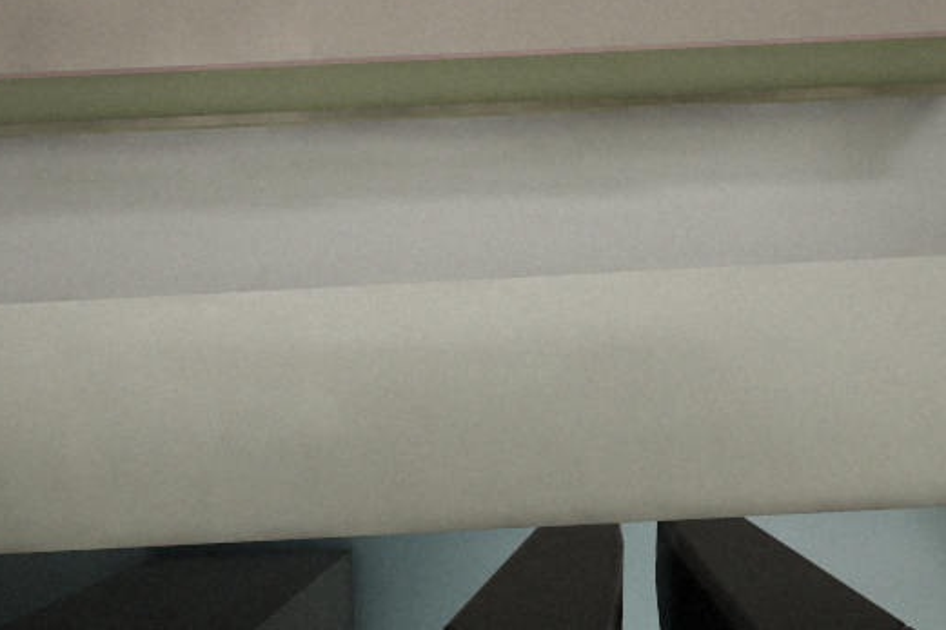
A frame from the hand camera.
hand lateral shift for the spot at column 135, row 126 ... left 7.1 centimetres
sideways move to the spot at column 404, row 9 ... left 2.6 centimetres
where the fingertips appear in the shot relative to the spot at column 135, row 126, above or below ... below
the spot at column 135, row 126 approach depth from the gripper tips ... 8.4 centimetres
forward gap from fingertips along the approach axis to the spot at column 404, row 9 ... 5.3 centimetres
